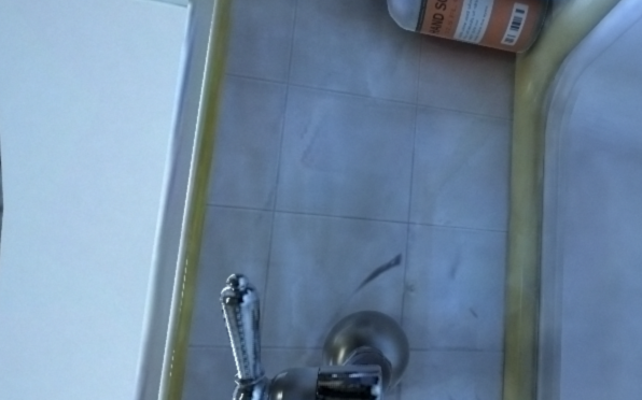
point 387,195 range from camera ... 35cm.
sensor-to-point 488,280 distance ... 33cm.
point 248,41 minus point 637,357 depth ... 14cm.
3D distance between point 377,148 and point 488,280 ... 15cm.
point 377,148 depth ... 36cm.
